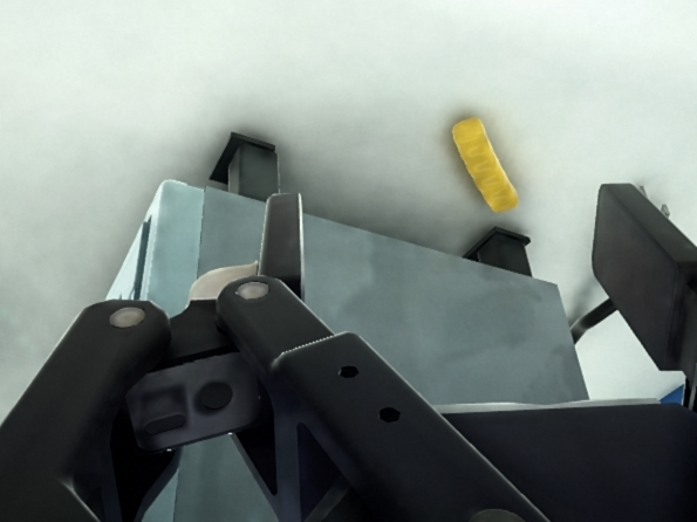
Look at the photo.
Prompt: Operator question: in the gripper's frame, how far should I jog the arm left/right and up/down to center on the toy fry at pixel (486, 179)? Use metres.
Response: right 0.044 m, down 0.052 m

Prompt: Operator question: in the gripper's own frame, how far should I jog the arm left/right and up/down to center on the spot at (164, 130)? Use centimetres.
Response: left 8.7 cm, down 3.0 cm

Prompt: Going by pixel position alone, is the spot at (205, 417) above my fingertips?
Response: no

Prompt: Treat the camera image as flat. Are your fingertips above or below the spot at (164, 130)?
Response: below

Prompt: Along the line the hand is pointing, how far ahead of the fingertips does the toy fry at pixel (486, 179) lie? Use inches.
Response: approximately 5.5 in

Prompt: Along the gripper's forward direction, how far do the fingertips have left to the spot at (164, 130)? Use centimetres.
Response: approximately 14.1 cm

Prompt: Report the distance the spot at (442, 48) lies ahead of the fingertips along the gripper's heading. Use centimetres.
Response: approximately 12.5 cm

